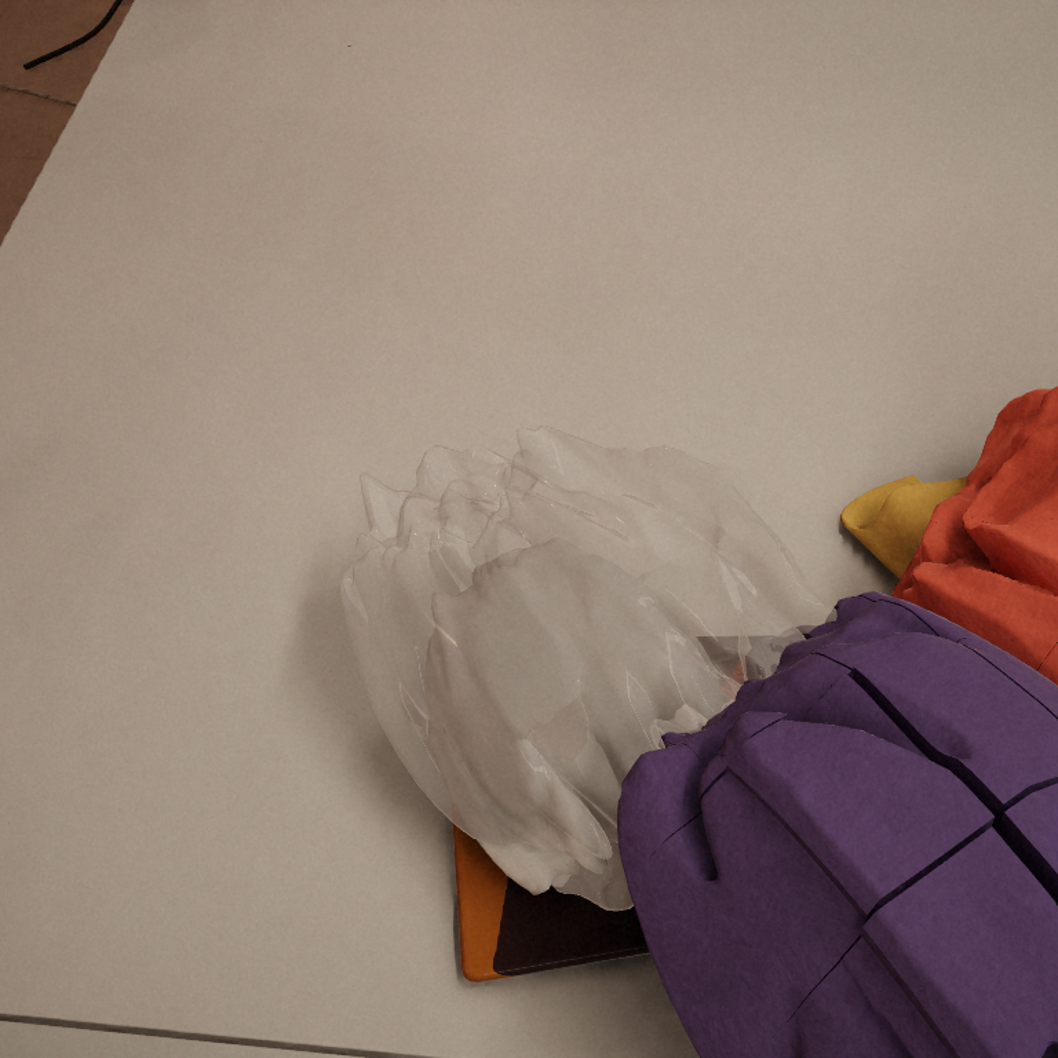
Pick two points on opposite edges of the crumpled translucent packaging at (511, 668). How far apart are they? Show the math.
True span ≈ 12.7 cm
Edges: (424, 792), (669, 447)
Apparent span = √((669 − 424)² + (792 − 447)²) = 423 px
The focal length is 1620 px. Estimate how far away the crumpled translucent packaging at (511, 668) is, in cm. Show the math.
Distance from the camera = focal length × true span ÷ apparent span = 1620 × 12.7 ÷ 423 = 48.6 cm
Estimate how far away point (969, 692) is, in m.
0.41
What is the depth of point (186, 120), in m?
0.76
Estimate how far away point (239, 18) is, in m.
0.82
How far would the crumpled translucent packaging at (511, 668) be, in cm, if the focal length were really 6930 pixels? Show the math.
Distance from the camera = focal length × true span ÷ apparent span = 6930 × 12.7 ÷ 423 = 208.1 cm
